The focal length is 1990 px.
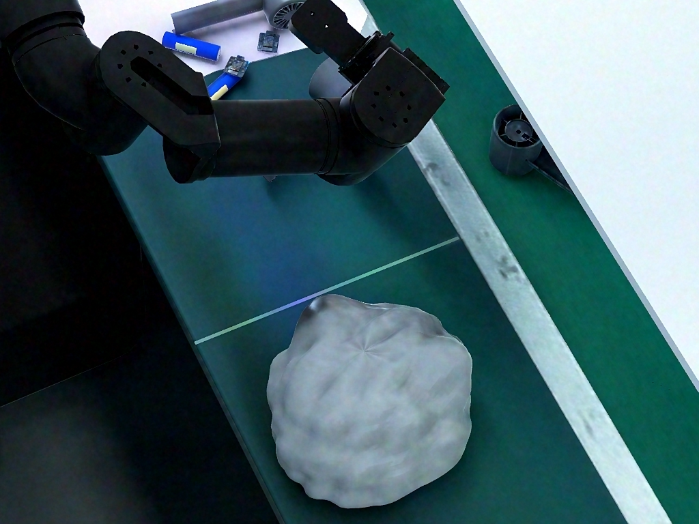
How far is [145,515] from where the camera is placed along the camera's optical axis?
2.861 meters

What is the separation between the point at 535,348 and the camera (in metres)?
2.190

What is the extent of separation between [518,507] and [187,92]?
1.941 feet

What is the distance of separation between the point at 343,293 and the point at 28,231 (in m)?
0.671

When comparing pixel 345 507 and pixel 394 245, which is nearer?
pixel 345 507

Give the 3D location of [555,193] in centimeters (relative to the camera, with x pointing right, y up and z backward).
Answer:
(23.9, 7.9, -229.8)

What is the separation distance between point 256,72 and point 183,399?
2.464 feet

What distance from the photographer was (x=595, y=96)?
1.666 metres

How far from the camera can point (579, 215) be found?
89.98 inches

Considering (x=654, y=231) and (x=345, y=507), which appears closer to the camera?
(x=654, y=231)

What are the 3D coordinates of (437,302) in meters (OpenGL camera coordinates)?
(0.099, -0.045, -2.214)

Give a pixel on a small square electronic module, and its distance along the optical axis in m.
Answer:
[235, 67], 2.326 m

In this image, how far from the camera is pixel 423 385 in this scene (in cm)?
204.6

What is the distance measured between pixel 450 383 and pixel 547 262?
263 millimetres

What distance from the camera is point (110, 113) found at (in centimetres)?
183.4

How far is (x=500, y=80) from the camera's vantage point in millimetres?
2372

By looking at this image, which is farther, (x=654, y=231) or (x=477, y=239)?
(x=477, y=239)

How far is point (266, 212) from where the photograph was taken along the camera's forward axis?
2.260m
